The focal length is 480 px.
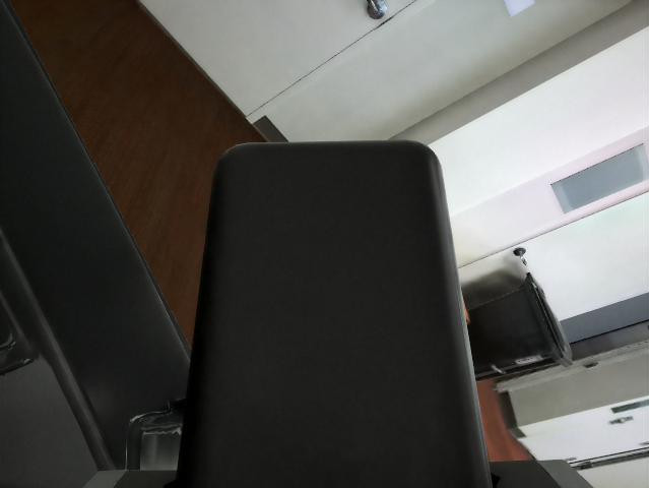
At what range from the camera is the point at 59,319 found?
19.3 centimetres

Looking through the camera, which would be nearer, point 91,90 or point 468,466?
point 468,466

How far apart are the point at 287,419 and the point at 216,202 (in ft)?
0.143

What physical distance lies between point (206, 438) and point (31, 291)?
15.0 cm

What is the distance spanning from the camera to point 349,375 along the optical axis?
7.6 cm

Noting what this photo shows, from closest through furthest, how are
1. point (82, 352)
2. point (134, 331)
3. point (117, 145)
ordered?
point (82, 352) < point (134, 331) < point (117, 145)

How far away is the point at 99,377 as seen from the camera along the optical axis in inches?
7.81

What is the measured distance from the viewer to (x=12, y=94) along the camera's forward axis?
22.3 cm

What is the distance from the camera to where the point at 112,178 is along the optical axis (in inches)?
65.44

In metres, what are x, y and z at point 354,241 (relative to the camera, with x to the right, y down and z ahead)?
(0.006, 0.000, 0.087)

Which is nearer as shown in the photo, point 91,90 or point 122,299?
point 122,299

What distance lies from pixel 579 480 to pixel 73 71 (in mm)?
2005

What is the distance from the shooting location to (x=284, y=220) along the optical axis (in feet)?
0.294

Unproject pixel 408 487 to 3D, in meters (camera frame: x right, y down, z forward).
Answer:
(0.012, 0.035, 0.068)

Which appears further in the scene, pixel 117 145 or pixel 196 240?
pixel 196 240

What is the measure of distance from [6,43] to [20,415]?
183 millimetres

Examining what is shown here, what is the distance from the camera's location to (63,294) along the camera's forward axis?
0.656ft

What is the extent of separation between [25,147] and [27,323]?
0.092 meters

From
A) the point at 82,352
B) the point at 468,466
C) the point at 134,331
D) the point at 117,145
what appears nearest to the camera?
the point at 468,466

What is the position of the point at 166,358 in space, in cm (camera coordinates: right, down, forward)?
(-7.9, 5.7, 23.8)

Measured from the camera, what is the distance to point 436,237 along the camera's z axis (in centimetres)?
8.8

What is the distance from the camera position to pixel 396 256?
0.085 metres
